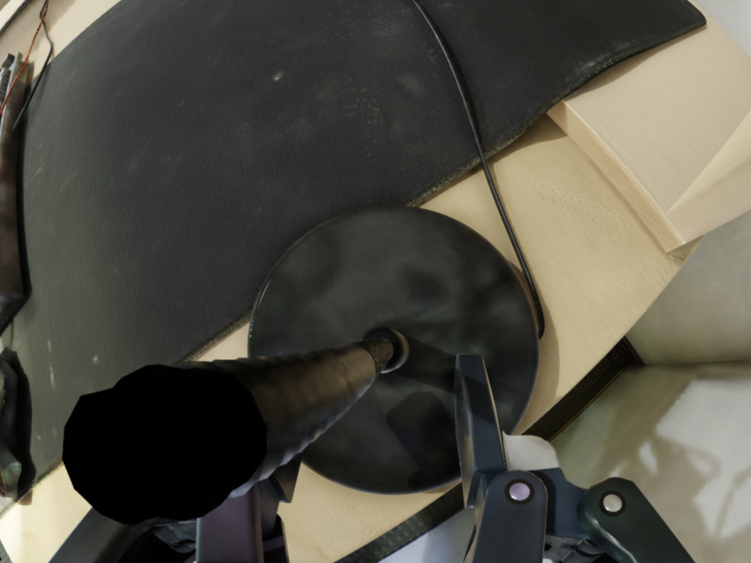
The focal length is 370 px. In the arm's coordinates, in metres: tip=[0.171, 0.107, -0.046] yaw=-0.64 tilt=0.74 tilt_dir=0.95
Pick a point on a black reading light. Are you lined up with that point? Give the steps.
Black reading light: pixel (359, 412)
Where the gripper would land if lowered straight down: (389, 369)
Error right in the image ~ -0.011 m
Error up in the image ~ -0.017 m
Image right, in the arm's axes = (cos(yaw), sin(yaw)) = (cos(-0.64), sin(-0.64)) = (0.802, -0.597)
Image up, in the arm's axes = (-sin(yaw), cos(yaw)) = (0.597, 0.802)
Move = error right * image right + error up * image up = -0.011 * (0.802, -0.597) + (-0.017) * (0.597, 0.802) = (-0.019, -0.007) m
Target = tip + move = (0.171, 0.107) + (-0.019, -0.007) = (0.152, 0.100) m
Distance to move = sqrt((-0.019)**2 + (-0.007)**2) = 0.02025 m
Lined up (within 0.02 m)? 0.02025 >= 0.02, so no
